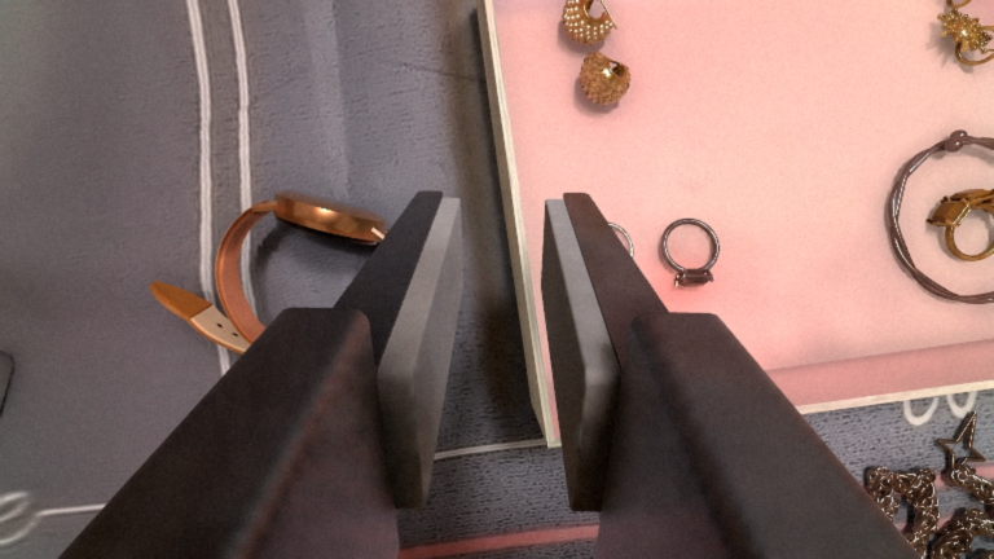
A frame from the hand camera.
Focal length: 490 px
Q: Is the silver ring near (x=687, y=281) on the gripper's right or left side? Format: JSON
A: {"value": "right"}
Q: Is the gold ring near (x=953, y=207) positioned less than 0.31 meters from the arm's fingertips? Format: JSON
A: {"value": true}
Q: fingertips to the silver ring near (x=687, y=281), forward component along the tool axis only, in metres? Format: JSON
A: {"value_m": 0.063}
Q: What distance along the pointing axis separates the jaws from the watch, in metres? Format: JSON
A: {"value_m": 0.062}
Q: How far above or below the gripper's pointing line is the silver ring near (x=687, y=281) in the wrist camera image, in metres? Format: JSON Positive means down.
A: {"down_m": 0.040}
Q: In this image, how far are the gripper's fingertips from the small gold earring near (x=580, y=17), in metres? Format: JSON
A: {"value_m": 0.111}
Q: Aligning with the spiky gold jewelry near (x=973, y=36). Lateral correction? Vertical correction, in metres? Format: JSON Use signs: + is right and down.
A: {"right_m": 0.159, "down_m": -0.032}
